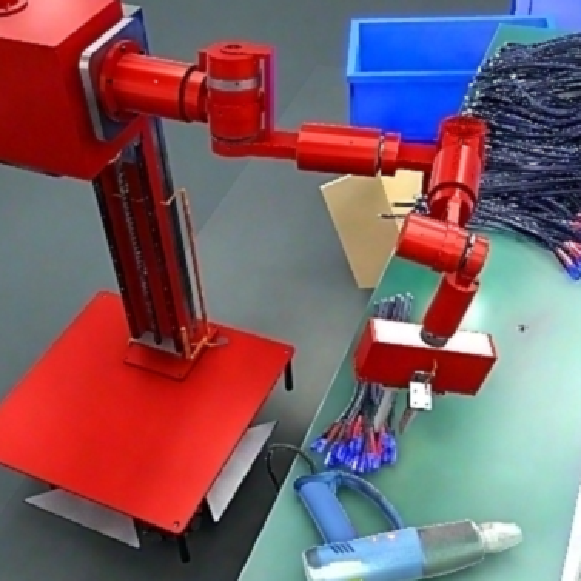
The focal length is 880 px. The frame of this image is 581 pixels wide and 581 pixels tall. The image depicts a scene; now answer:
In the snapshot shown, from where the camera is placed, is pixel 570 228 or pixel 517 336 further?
pixel 570 228

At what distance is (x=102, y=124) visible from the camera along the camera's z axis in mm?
1309

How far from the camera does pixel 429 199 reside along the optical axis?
43.18 inches

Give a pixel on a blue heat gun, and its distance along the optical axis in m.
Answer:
(393, 557), 1.047 m

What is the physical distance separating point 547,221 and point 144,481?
0.95 metres

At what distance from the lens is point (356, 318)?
2.54 m

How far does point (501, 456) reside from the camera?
1.23m

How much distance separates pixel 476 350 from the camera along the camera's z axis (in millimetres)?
1107

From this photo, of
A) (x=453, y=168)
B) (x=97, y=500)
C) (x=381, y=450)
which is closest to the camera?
(x=453, y=168)

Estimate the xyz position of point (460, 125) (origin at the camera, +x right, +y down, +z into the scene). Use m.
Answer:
(0.229, -0.222, 1.217)

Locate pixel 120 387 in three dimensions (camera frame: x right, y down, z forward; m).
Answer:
(-0.396, 0.226, 2.024)

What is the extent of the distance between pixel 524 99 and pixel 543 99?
0.04 metres

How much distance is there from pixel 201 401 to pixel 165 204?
0.48 metres

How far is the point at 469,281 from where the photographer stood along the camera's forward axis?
1022 millimetres

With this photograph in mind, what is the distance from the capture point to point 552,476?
1.21m

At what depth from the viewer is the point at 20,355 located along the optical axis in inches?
98.19

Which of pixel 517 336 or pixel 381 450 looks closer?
pixel 381 450

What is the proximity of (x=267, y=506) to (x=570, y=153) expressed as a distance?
41.36 inches
